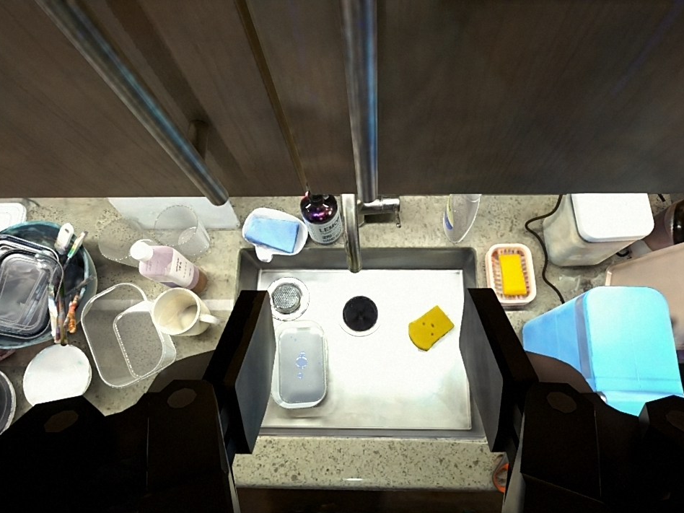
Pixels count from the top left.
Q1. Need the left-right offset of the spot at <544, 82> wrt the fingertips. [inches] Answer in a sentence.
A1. The off-center distance of the spot at <544, 82> from the gripper centerline is 3.3 in to the right.

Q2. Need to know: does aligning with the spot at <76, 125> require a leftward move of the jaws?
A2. Yes

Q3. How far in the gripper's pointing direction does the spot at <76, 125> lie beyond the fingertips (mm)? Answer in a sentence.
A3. Looking down the gripper's axis, the fingertips are behind the spot at <76, 125> by 139 mm.

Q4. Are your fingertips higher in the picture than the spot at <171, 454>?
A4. Yes.

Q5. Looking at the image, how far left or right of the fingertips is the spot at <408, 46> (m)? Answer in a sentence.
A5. The lateral move that lines the hand up with the spot at <408, 46> is 0.018 m to the right.

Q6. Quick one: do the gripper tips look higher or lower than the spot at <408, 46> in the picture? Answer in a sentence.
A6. The gripper tips are lower in the picture.

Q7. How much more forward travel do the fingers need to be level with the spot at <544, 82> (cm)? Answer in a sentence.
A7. The spot at <544, 82> lies ahead of the gripper tips, along the gripper axis, by 11.2 cm.

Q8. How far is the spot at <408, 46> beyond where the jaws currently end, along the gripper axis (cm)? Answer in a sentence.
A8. Along the tool axis, the spot at <408, 46> sits beyond the tool tip by 9.8 cm.

